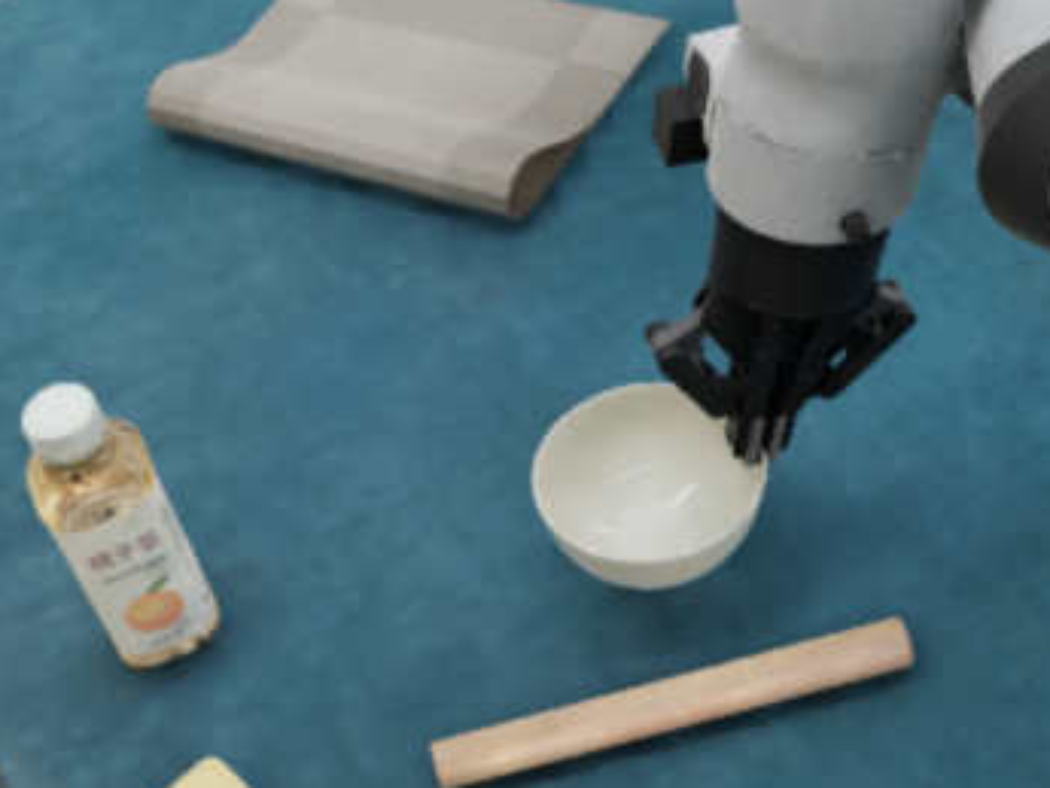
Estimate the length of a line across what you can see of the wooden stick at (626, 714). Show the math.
True size ~ 24.1 cm
Endpoints: (435, 766), (909, 639)
Size in pixels = sqrt((909 - 435)**2 + (766 - 639)**2) = 491 px
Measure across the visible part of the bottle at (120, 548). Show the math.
True size ~ 6.1 cm
Endpoints: (75, 571), (177, 520)
Size in pixels = sqrt((177 - 75)**2 + (571 - 520)**2) = 114 px
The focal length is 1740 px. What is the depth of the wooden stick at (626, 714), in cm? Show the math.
Depth = focal length * true size / size in pixels = 1740 * 24.1 / 491 = 85.4 cm
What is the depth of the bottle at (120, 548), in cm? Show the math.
Depth = focal length * true size / size in pixels = 1740 * 6.1 / 114 = 93.1 cm
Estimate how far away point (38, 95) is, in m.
1.326
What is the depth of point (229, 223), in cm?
118.7
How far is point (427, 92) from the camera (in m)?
1.200
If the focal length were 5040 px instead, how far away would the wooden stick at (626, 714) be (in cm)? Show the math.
Depth = focal length * true size / size in pixels = 5040 * 24.1 / 491 = 247.4 cm
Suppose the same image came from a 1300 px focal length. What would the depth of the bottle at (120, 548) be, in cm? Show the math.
Depth = focal length * true size / size in pixels = 1300 * 6.1 / 114 = 69.6 cm
